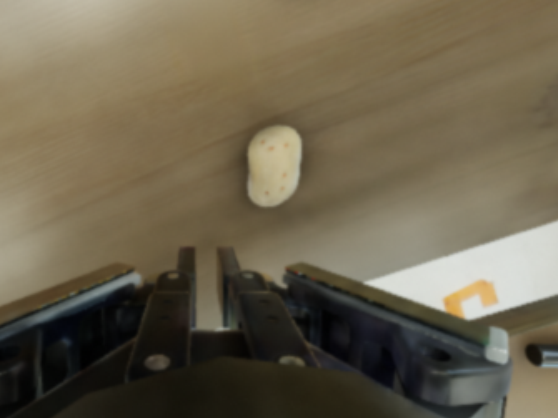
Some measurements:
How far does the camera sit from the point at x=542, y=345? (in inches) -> Approximately 8.4 inches
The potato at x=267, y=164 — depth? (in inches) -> Approximately 10.0 inches
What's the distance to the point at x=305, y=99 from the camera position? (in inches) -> Approximately 10.8 inches
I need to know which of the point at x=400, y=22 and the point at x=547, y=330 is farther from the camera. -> The point at x=400, y=22
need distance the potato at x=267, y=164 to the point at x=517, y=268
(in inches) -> Approximately 51.1 inches
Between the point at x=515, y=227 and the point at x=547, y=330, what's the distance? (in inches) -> Approximately 6.2 inches
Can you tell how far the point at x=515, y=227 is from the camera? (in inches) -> Approximately 14.0 inches
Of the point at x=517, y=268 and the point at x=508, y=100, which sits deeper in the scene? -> The point at x=517, y=268
